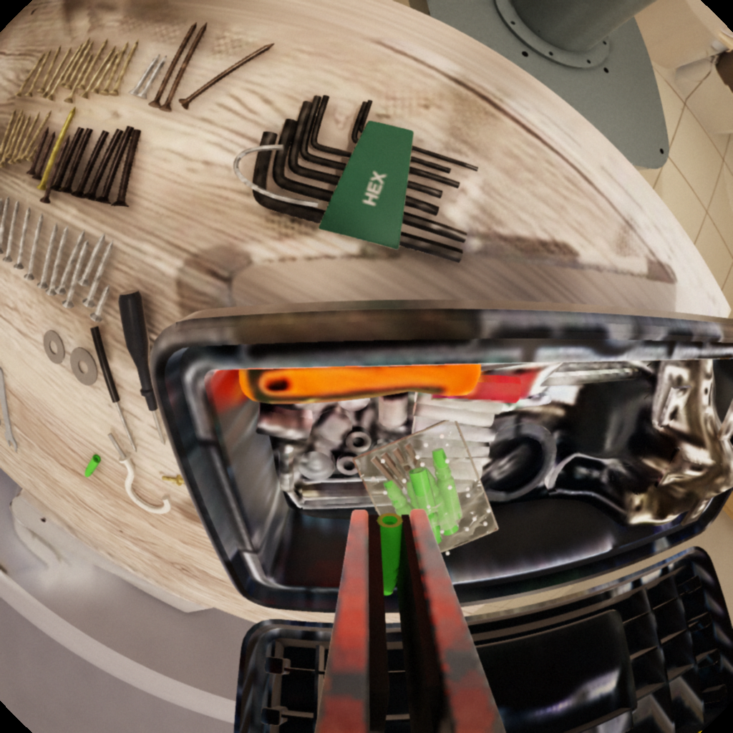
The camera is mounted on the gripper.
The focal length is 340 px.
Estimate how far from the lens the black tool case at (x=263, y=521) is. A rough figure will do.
Depth: 11 centimeters.

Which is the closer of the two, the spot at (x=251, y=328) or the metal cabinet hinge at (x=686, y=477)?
The spot at (x=251, y=328) sits closer.

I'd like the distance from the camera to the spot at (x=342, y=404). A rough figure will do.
Its depth is about 13 centimeters.

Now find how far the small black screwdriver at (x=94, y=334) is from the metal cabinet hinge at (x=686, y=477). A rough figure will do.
Looks like 29 centimeters.

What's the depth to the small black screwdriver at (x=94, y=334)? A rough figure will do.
Estimated at 14 centimeters.

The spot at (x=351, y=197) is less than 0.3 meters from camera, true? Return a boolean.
True

